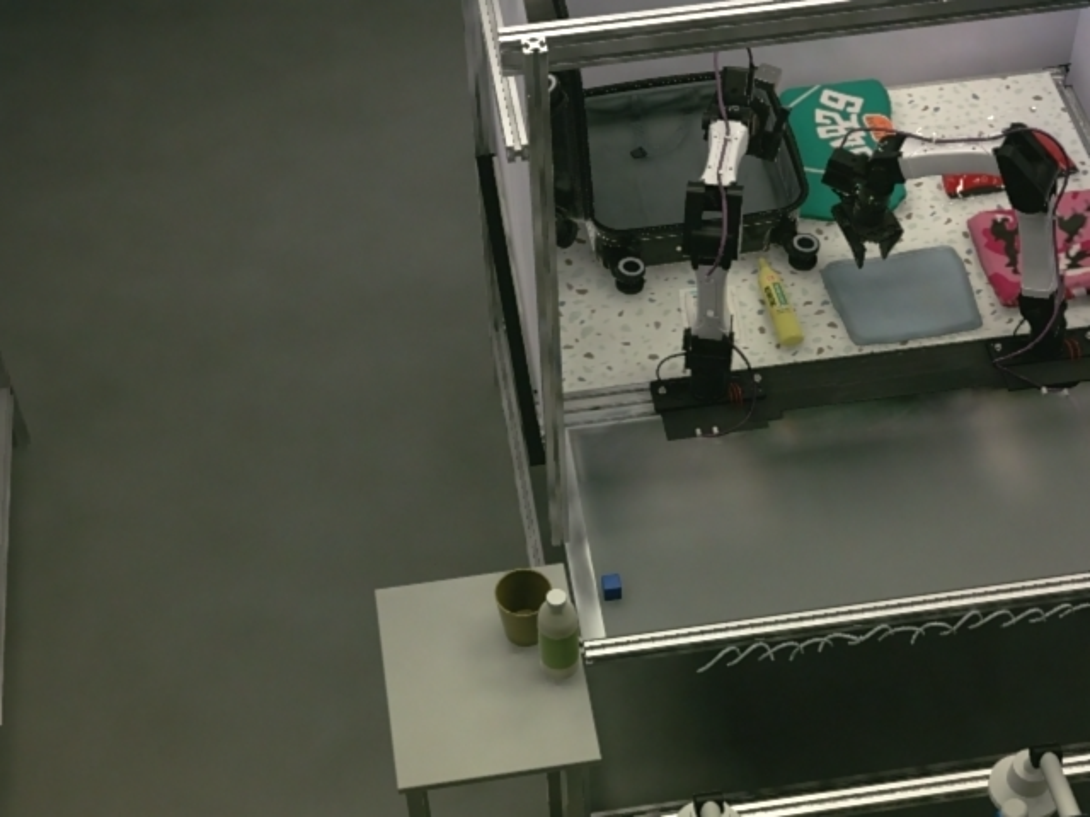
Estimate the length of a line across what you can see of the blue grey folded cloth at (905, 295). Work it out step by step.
Real size ≈ 26.1 cm
Endpoints: (832, 306), (972, 286)
Size in the image = √((972 - 832)² + (306 - 286)²) = 141 px
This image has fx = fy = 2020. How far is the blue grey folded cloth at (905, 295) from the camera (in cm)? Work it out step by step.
Distance = focal length · real size / size in the image = 2020 · 26.1 / 141 = 373.9 cm
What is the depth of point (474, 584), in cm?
331.9
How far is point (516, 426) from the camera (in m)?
4.31
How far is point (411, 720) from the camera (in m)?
3.15
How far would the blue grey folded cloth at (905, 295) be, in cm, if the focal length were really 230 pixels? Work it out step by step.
Distance = focal length · real size / size in the image = 230 · 26.1 / 141 = 42.6 cm
